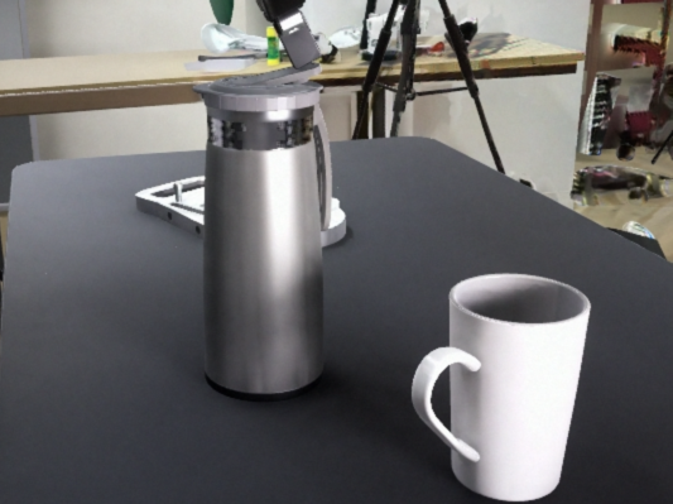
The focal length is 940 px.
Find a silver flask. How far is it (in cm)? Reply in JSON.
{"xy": [251, 297], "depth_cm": 69.0}
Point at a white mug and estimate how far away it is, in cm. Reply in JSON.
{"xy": [501, 388], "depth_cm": 56.2}
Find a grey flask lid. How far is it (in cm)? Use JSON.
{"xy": [253, 87], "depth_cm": 65.6}
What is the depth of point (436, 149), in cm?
148.3
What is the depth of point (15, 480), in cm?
62.2
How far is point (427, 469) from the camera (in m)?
0.629
